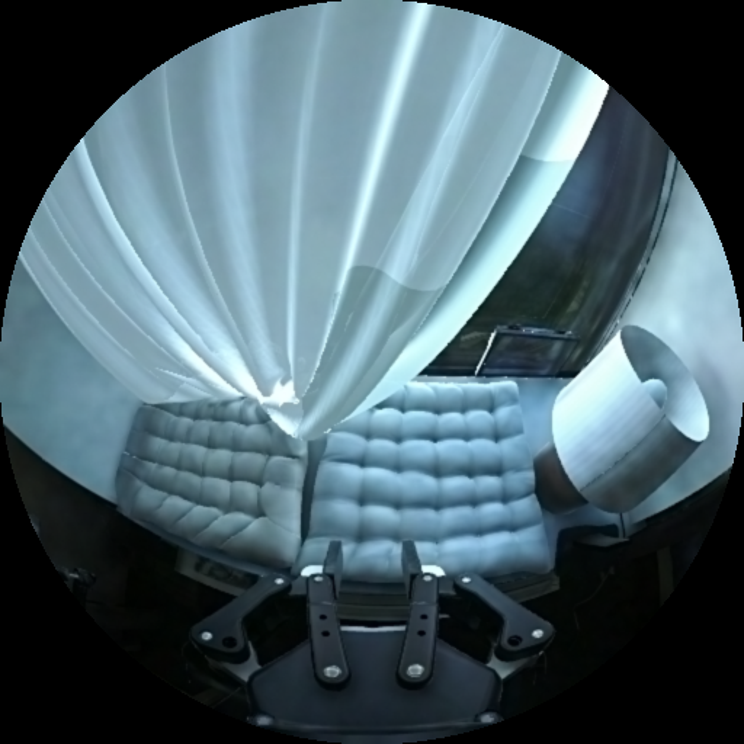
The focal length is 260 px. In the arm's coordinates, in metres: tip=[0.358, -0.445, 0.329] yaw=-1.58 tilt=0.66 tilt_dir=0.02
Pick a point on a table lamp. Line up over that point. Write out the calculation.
Table lamp: at (656, 407)
Where the gripper would land: (376, 556)
Gap right in the image ≈ 0.314 m
Gap up in the image ≈ 0.069 m
Image right, in the arm's axes = (cos(yaw), sin(yaw)) = (cos(-1.58), sin(-1.58)) = (-0.009, -1.000)
Image up, in the arm's axes = (-sin(yaw), cos(yaw)) = (1.000, -0.009)
Move = gap right * image right + gap up * image up = 0.314 * (-0.009, -1.000) + 0.069 * (1.000, -0.009) = (0.066, -0.315) m
Goal = tip + move = (0.358, -0.445) + (0.066, -0.315) = (0.424, -0.760) m
Distance to move = sqrt(0.066^2 + (-0.315)^2) = 0.322 m
Already lined up (within 0.02 m)? 0.322 >= 0.02, so no
